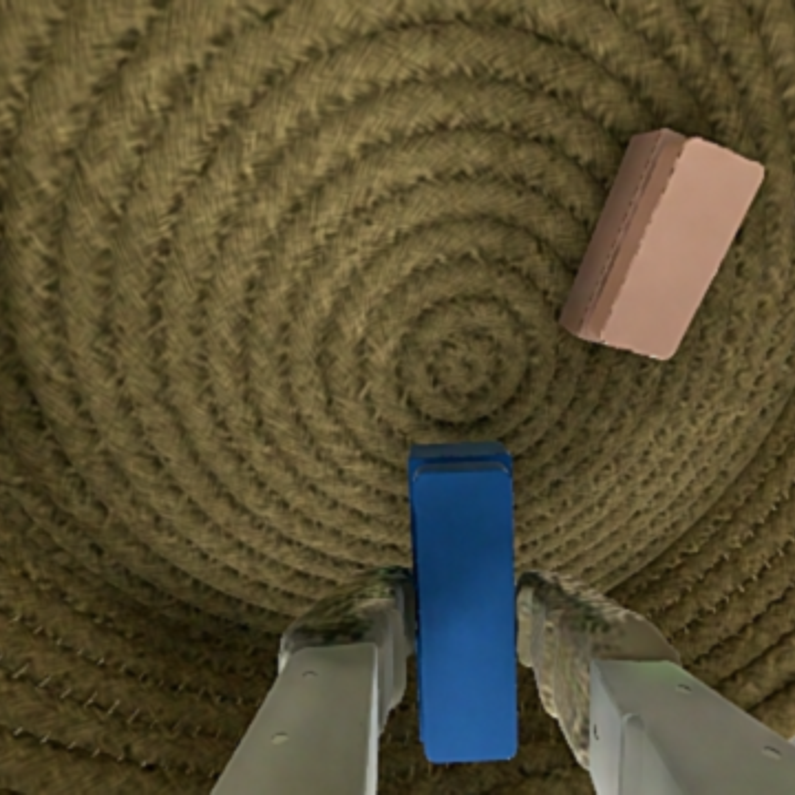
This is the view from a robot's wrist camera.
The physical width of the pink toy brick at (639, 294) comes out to 2.3cm.
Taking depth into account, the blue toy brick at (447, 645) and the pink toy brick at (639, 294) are 7.1cm apart.
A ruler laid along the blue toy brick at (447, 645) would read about 5.7cm.
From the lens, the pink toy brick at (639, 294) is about 8.1cm away.
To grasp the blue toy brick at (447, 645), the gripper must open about 1.7cm.
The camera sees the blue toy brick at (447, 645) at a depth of 7.9cm.
